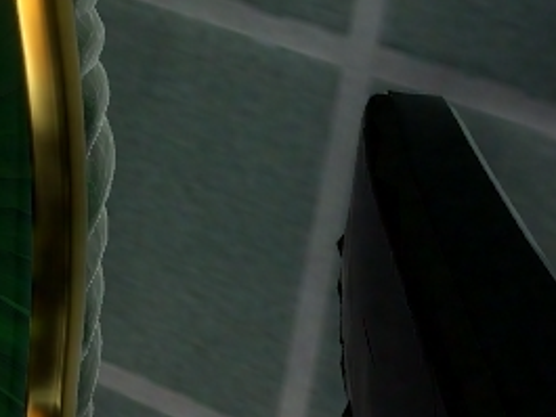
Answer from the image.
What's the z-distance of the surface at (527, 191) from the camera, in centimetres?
13.6 cm
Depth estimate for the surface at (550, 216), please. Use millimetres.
136 mm
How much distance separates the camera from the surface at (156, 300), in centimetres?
15.8 cm
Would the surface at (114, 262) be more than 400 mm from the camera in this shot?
no
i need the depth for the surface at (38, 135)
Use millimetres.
106 mm
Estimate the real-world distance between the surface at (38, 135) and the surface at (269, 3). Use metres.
0.040 m
